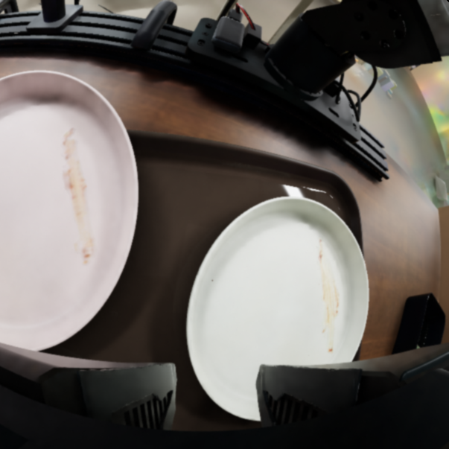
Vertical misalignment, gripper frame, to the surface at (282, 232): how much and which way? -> In the tool frame, the up-or-down offset from the tool line to the surface at (282, 232) is 75 mm up.
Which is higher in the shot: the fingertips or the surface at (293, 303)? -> In the shot, the surface at (293, 303) appears higher than the fingertips.
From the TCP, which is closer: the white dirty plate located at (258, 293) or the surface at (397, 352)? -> Given the white dirty plate located at (258, 293) and the surface at (397, 352), the closer one to the gripper is the white dirty plate located at (258, 293).
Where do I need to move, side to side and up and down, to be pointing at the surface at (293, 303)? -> In the wrist camera view, aligning the jaws with the surface at (293, 303) takes a move of 66 mm right and 16 mm up.
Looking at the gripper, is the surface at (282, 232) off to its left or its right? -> Aligning the TCP with the surface at (282, 232) requires a shift to the right.
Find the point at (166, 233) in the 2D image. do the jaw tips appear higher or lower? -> The jaw tips are lower in the 2D image.
